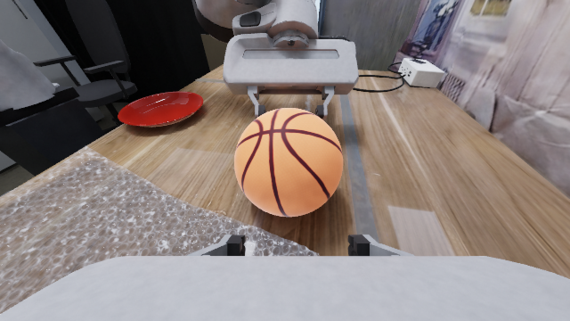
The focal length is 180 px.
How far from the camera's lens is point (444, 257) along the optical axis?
0.283 ft

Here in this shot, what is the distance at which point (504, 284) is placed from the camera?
0.218 feet

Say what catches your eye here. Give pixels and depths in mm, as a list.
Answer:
- orange ball (293,159): 142 mm
- white power strip box (416,72): 505 mm
- red plate (186,105): 430 mm

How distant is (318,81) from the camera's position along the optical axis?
0.853 ft

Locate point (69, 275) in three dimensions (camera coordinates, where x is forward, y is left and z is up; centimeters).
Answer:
(7.2, 8.7, -4.7)

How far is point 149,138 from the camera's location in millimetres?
335

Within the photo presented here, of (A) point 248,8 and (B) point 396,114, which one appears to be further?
(B) point 396,114

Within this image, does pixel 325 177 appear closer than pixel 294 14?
Yes

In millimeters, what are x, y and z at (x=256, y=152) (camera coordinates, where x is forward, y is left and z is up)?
(150, 23, 7)

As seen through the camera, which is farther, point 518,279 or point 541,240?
point 541,240

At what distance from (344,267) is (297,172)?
0.252 feet

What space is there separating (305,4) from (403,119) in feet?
0.969

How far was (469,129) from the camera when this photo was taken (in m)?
0.358

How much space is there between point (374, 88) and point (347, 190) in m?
0.414

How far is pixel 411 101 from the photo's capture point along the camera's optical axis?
458 mm

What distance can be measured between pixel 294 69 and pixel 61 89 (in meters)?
0.619

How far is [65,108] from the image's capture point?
454 mm

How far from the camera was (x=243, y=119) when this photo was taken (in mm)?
390
